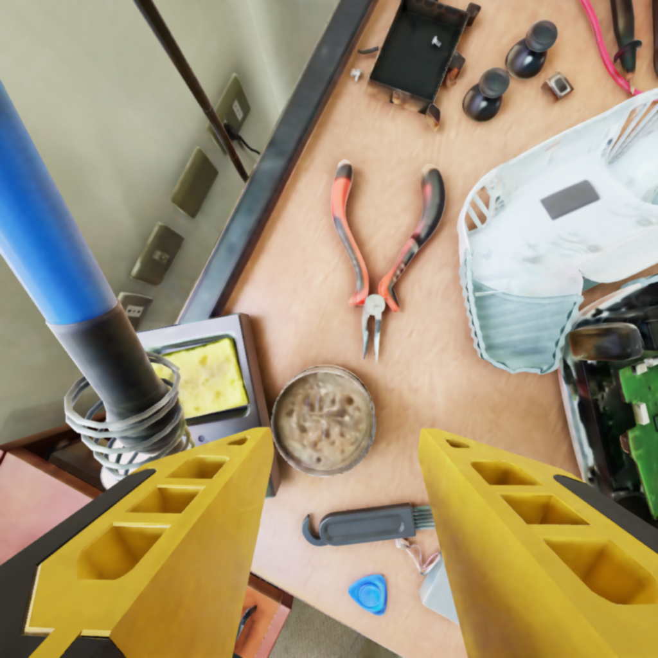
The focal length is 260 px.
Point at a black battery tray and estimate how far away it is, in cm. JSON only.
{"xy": [398, 76], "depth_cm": 17.7}
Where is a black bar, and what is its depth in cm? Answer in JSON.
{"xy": [286, 153], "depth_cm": 16.7}
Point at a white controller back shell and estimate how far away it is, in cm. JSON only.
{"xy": [552, 243], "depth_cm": 15.0}
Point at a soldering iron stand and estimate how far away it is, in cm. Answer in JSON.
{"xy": [257, 407], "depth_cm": 15.8}
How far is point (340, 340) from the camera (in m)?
0.17
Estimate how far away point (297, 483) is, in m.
0.17
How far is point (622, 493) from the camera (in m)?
0.15
